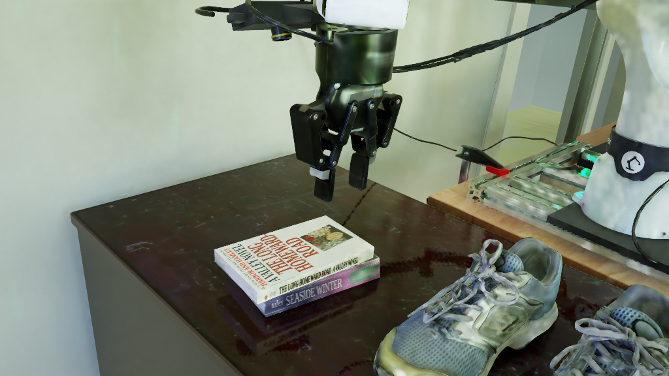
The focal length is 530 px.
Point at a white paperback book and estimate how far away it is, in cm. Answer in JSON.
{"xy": [268, 269], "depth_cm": 62.5}
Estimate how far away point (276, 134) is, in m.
1.116
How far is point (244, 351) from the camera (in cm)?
56.2
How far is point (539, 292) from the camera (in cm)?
54.9
